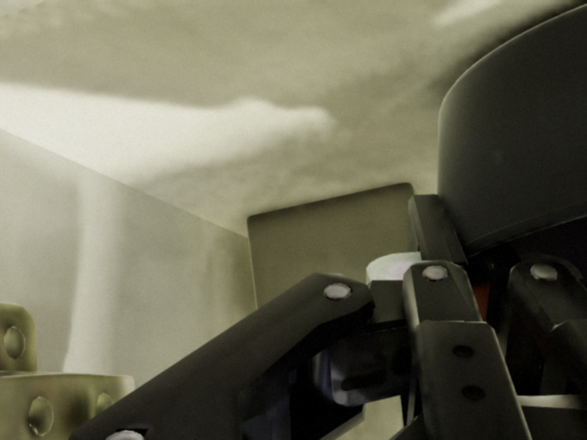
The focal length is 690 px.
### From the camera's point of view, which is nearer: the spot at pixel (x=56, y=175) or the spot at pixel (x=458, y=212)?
the spot at pixel (x=458, y=212)

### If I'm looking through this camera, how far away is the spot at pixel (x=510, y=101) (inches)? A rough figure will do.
6 in from the camera.

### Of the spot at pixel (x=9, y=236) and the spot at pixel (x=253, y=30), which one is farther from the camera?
The more distant is the spot at pixel (x=9, y=236).

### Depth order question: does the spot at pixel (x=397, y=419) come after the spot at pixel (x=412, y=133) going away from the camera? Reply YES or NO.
YES.

